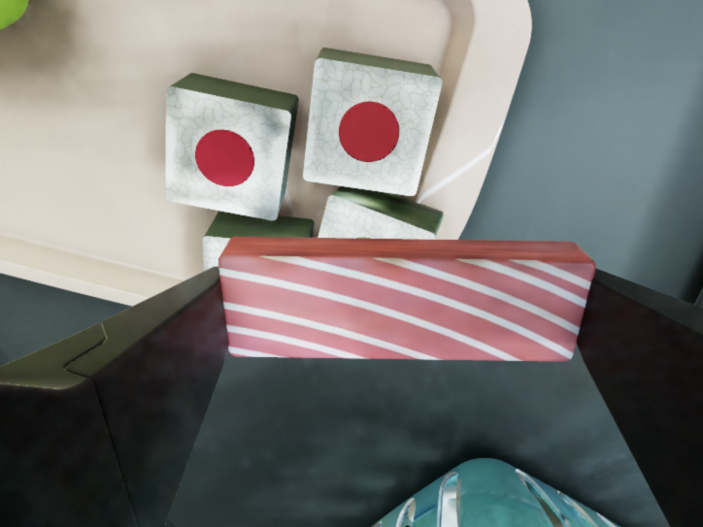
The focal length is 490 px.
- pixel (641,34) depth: 6.0 in.
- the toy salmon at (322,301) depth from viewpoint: 3.9 in.
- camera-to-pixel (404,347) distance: 4.2 in.
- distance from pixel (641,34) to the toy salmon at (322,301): 5.4 in.
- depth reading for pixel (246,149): 5.9 in.
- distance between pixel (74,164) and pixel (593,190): 7.6 in.
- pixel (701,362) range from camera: 2.8 in.
